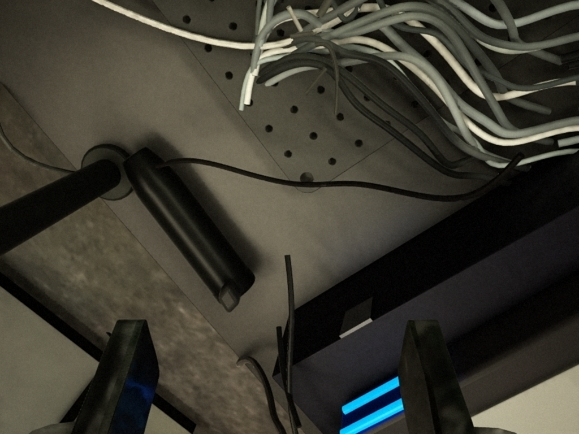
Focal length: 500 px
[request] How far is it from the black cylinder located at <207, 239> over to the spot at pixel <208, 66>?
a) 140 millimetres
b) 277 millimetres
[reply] a
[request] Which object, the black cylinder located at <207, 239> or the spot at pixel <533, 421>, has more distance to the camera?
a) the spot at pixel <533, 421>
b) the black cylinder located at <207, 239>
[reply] b
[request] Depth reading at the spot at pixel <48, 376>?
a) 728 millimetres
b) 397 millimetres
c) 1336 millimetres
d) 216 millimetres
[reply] c
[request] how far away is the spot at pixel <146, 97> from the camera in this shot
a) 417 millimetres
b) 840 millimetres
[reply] a
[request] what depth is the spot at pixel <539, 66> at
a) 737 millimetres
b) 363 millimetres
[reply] b
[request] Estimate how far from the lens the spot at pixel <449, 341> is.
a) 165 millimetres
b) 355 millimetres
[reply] b
